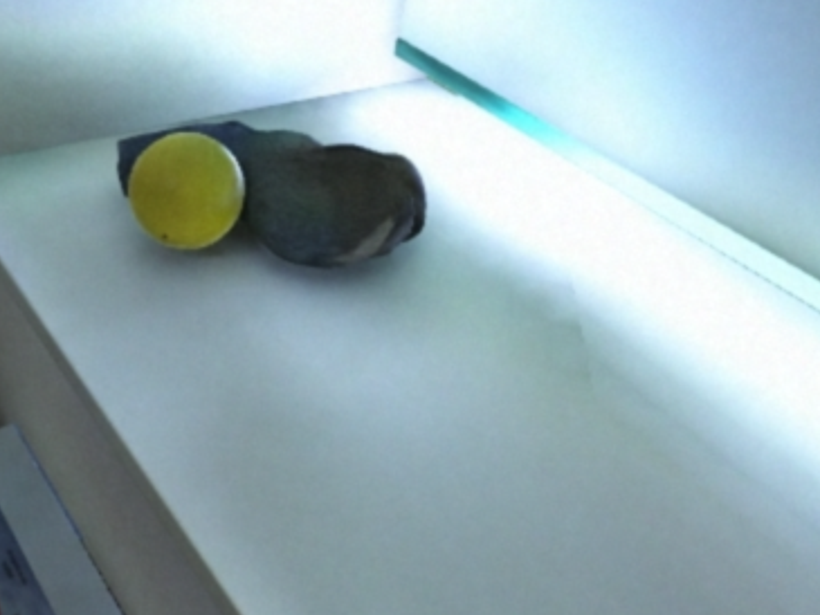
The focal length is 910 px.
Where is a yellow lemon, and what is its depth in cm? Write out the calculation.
Location: (196, 187)
Endpoints: (146, 231), (226, 150)
Span in pixels = sqrt((226 - 146)^2 + (231 - 150)^2) = 114 px
Actual span ≈ 6.7 cm
Distance from the camera = focal length * actual span / span in pixels = 910 * 6.7 / 114 = 53.5 cm
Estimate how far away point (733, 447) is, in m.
0.472
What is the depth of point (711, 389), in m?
0.510
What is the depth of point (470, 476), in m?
0.432
